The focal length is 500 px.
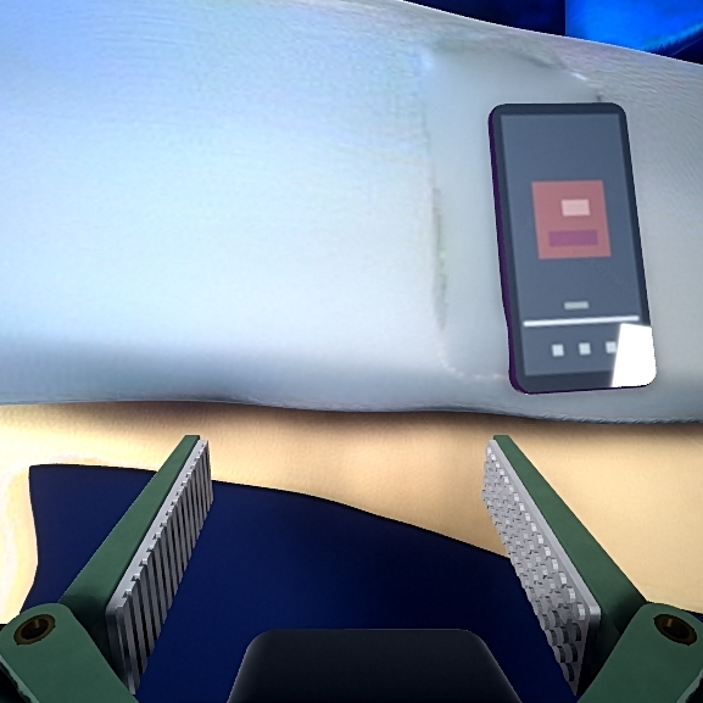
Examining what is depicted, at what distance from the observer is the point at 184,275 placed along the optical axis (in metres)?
0.246

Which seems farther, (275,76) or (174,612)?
(174,612)

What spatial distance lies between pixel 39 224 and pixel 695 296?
1.108 feet

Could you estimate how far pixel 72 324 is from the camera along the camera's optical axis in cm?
24.1

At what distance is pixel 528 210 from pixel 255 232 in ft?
0.454

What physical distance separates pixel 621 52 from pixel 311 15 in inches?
7.36

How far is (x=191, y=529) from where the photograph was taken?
14.0 centimetres

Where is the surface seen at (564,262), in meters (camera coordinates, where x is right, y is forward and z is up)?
(0.108, 0.257, 0.045)

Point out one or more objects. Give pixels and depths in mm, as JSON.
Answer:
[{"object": "phone", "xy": [558, 328], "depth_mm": 254}]

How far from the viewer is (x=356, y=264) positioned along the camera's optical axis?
251mm

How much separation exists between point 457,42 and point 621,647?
29.4 centimetres

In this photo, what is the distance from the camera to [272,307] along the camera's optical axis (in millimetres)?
247

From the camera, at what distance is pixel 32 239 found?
9.53 inches

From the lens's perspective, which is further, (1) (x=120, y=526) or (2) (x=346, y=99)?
(2) (x=346, y=99)

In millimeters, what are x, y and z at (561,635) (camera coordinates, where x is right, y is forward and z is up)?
(43, 107, -59)

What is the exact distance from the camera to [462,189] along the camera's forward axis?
0.260 metres

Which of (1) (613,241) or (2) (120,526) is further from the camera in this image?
(1) (613,241)

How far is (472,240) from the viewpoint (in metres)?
0.259
